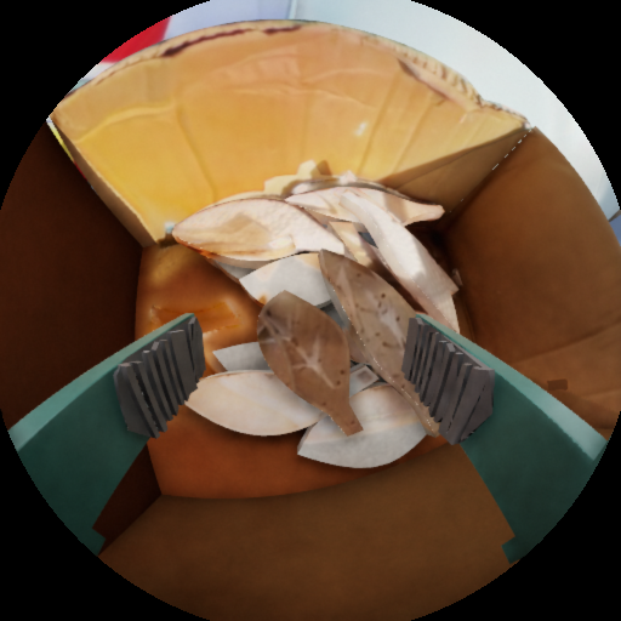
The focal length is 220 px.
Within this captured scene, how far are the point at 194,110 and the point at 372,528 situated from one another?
211 mm

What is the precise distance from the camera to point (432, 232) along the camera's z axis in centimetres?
18.3

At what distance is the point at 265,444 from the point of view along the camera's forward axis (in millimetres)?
120

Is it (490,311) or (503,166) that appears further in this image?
(490,311)

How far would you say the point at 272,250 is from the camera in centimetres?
12.4

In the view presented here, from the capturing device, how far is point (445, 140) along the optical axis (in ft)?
0.316

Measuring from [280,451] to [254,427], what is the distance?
0.029 metres

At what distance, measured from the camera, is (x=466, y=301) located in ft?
0.537

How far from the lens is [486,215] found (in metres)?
0.124

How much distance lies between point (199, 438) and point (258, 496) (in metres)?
0.055

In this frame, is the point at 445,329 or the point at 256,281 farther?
the point at 256,281

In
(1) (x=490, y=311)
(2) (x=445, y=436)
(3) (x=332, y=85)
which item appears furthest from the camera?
(1) (x=490, y=311)

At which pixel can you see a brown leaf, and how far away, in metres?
[305, 357], 0.104 metres

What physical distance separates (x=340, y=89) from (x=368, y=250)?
0.098m

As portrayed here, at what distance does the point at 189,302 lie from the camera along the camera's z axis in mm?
141

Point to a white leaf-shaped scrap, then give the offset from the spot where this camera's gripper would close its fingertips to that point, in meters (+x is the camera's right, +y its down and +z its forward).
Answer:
(393,235), offset (0.053, -0.058, 0.043)

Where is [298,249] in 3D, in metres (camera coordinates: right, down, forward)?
(-0.007, -0.035, 0.126)

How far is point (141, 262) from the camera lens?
5.70 inches

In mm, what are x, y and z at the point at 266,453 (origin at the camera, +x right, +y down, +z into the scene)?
(-27, 88, 118)
